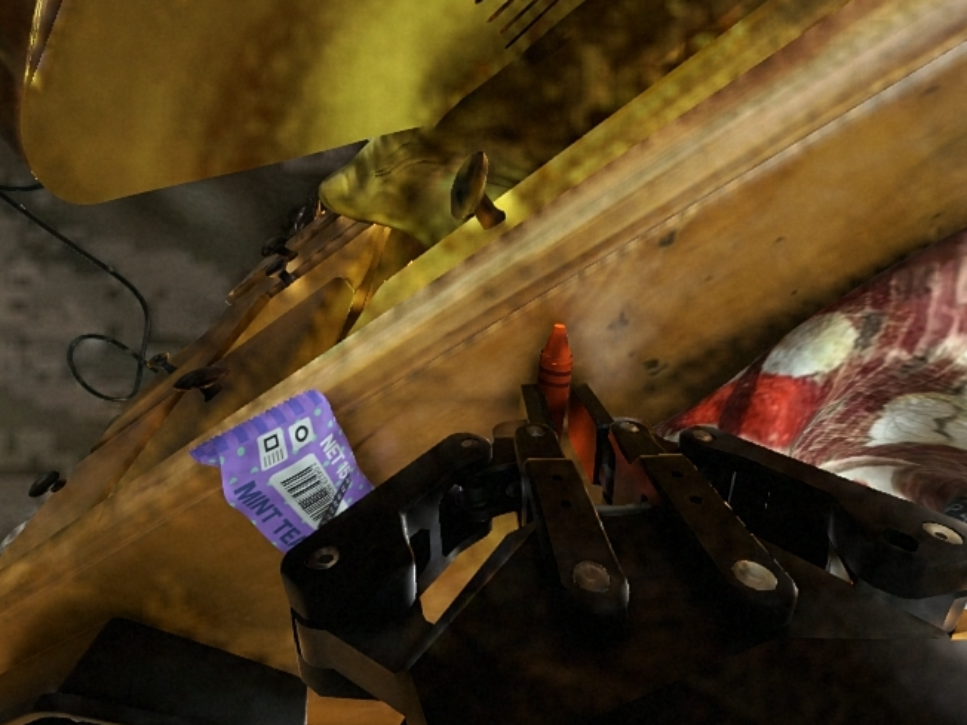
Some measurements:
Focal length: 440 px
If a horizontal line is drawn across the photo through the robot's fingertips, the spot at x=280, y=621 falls below it.
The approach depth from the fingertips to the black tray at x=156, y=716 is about 2.2cm.
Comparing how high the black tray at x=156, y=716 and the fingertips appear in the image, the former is lower.
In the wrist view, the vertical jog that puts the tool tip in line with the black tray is 18.4cm down.
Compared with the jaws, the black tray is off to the left.
